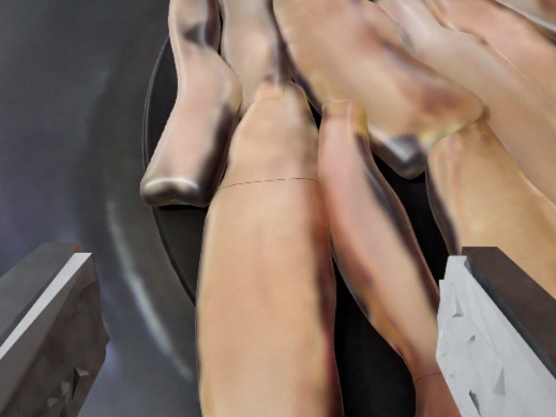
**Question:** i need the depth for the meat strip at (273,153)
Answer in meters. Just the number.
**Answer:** 0.17

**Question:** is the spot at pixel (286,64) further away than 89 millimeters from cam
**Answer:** yes

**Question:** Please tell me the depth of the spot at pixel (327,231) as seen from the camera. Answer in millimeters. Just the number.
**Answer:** 160

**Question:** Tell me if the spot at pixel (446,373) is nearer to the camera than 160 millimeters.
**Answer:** yes

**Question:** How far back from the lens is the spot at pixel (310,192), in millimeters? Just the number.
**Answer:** 165

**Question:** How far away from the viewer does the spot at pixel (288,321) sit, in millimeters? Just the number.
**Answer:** 141

